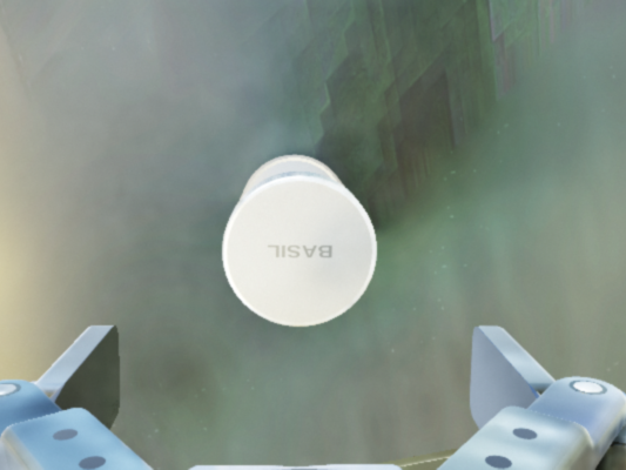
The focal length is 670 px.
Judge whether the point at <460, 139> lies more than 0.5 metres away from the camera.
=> no
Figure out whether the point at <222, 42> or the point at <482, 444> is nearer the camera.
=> The closer one is the point at <482, 444>.
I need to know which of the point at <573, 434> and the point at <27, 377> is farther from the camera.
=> The point at <27, 377> is farther.
